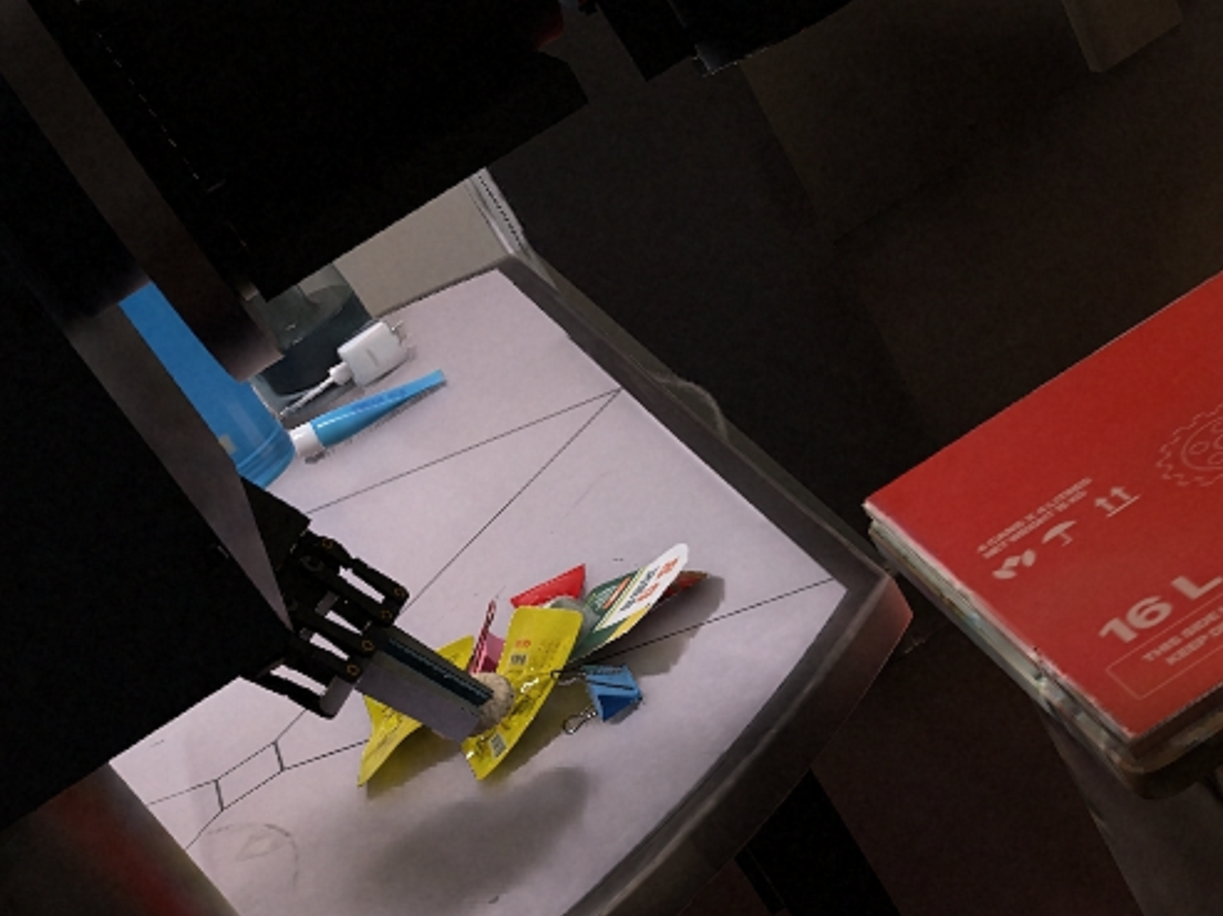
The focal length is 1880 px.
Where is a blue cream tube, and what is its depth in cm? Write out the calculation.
Location: (353, 423)
Opposite edges: (317, 436), (443, 373)
Size in pixels = √((443 - 317)² + (436 - 373)²) = 141 px
True size ≈ 12.2 cm
Depth = focal length · true size / size in pixels = 1880 · 12.2 / 141 = 162.7 cm
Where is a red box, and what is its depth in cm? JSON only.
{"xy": [1169, 435], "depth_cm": 119.1}
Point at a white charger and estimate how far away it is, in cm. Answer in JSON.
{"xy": [358, 363], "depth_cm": 172.2}
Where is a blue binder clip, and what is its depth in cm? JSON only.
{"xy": [621, 688], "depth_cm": 106.8}
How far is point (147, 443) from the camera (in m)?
0.496
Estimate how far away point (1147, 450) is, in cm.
118.9
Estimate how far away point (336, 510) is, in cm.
152.8
